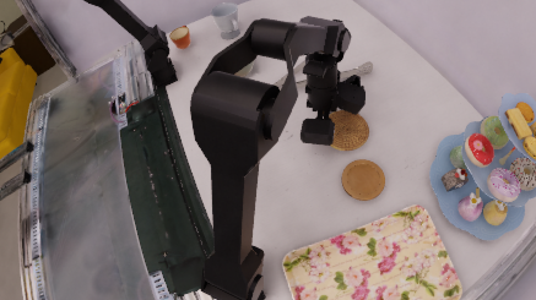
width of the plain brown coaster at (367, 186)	0.09 meters
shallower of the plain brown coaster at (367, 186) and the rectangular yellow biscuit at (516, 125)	The rectangular yellow biscuit
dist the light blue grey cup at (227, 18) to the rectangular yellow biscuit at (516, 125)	0.77 meters
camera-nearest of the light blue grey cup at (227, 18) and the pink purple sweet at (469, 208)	The pink purple sweet
